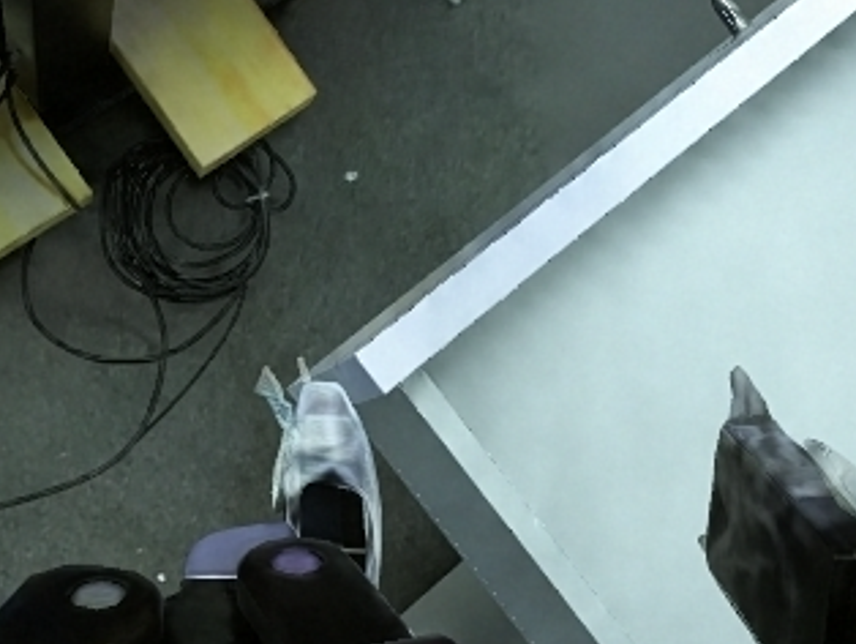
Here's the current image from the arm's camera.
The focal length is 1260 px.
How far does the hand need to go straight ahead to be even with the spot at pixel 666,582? 318mm
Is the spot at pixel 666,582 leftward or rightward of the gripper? right
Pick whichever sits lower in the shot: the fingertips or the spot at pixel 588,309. the fingertips
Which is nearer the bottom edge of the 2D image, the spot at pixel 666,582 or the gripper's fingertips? the spot at pixel 666,582
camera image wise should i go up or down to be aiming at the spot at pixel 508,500 down
